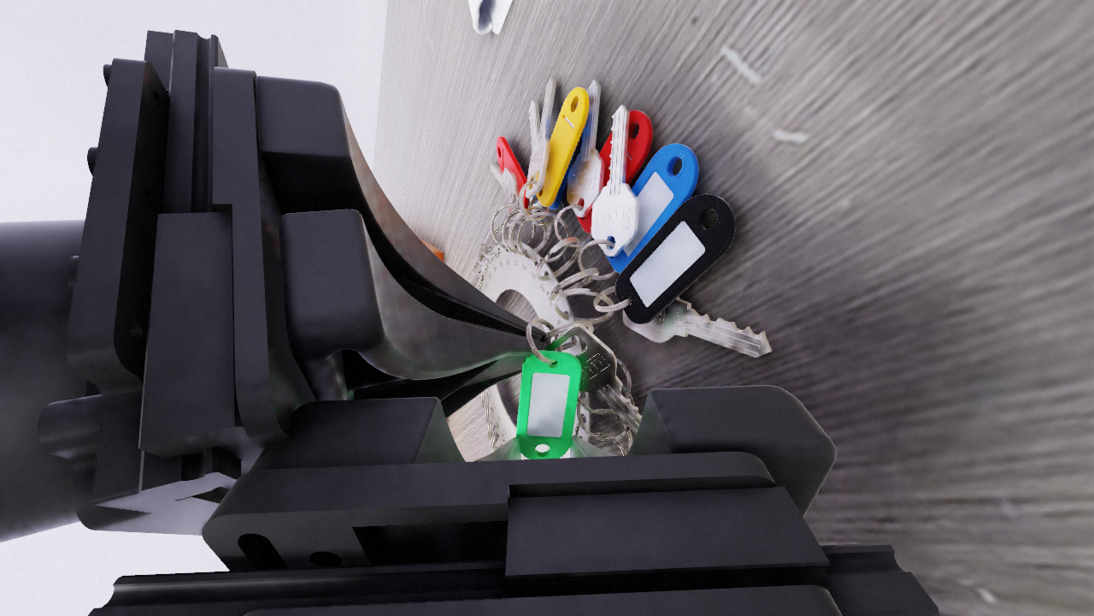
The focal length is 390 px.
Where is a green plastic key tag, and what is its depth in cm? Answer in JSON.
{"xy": [537, 424], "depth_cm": 15.4}
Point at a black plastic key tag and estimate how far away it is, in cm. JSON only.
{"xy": [691, 252], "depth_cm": 12.2}
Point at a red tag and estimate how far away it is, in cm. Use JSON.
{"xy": [637, 160], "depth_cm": 14.0}
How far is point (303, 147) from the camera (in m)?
0.060
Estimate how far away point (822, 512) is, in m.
0.103
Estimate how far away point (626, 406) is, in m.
0.147
